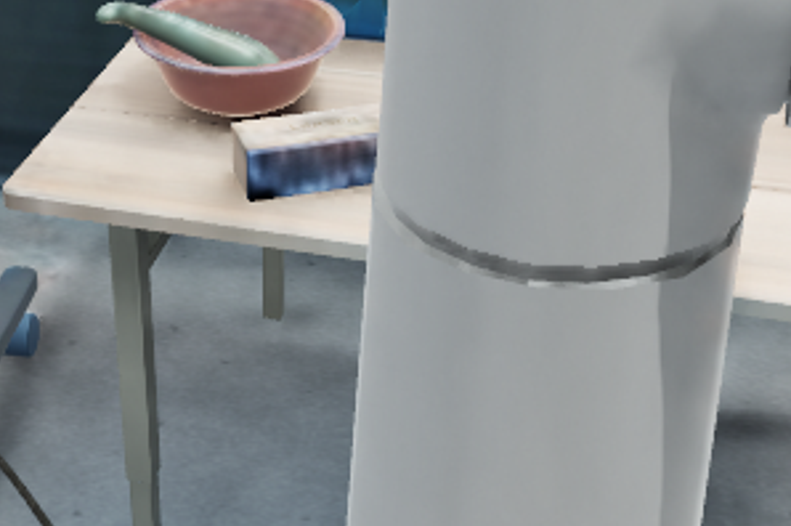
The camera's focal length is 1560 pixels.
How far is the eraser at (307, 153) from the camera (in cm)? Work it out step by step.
True size ≈ 6.0 cm
Edges: (303, 114), (313, 193)
Size in pixels = √((313 − 303)² + (193 − 114)²) = 80 px
Depth = focal length × true size / size in pixels = 1560 × 6.0 / 80 = 117.0 cm
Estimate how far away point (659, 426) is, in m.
0.646
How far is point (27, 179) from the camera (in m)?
1.150
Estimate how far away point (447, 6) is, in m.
0.579
